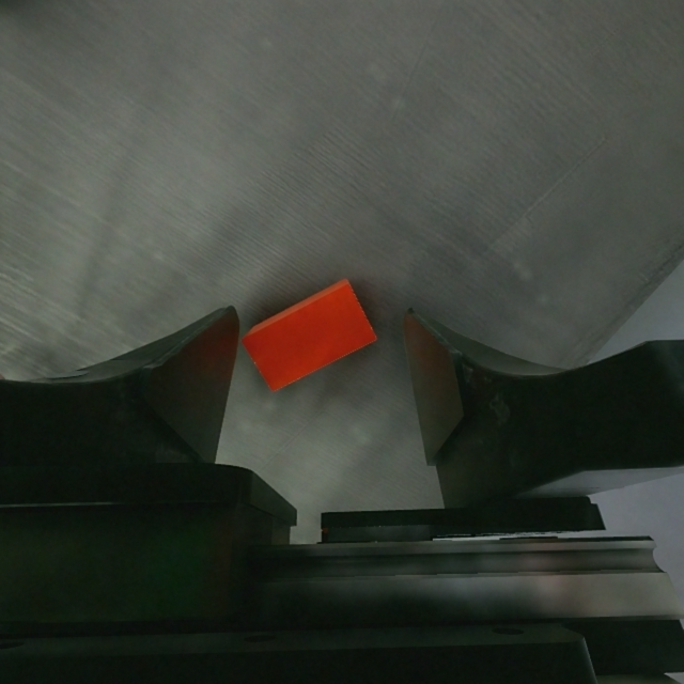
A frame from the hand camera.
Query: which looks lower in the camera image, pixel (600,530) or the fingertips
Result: Pixel (600,530).
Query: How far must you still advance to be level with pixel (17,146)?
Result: ~2.3 inches.
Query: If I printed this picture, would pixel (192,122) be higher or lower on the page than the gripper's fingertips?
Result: Higher.
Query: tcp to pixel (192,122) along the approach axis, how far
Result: ~2.6 inches.
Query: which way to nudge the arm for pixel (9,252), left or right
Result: Left.
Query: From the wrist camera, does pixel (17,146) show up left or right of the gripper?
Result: Left.
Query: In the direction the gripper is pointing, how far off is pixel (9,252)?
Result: ~1.1 inches.
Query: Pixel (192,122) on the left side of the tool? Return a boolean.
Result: True
